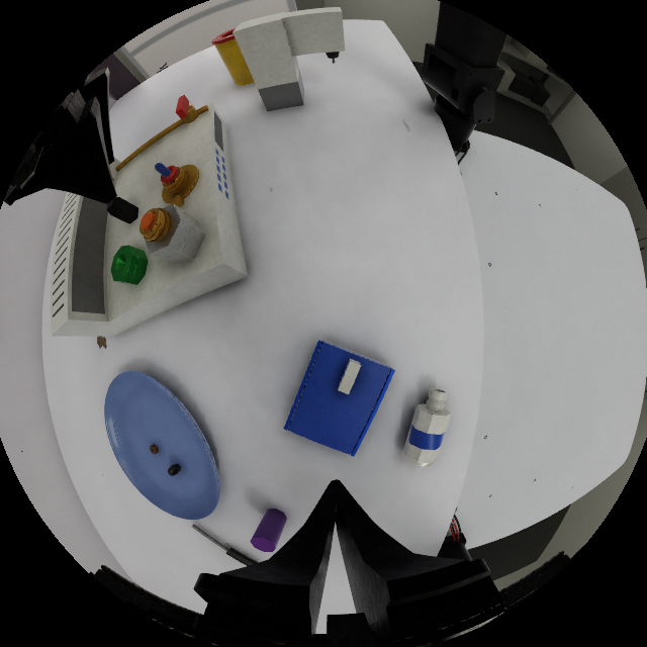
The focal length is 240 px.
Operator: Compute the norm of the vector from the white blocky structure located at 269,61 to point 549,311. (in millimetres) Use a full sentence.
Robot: Taking depth into account, the white blocky structure located at 269,61 and point 549,311 are 449 millimetres apart.
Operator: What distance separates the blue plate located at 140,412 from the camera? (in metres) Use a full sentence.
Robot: The blue plate located at 140,412 is at a depth of 0.210 metres.
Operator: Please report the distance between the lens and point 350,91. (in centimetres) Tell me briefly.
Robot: Point 350,91 appears at a camera distance of 19.9 centimetres.
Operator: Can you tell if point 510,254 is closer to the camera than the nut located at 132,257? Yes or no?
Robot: No
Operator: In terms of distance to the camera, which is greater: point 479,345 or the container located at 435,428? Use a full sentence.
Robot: Between the container located at 435,428 and point 479,345, the one that lies farther from the camera is point 479,345.
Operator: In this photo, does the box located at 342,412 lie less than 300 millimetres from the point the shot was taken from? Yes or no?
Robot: Yes
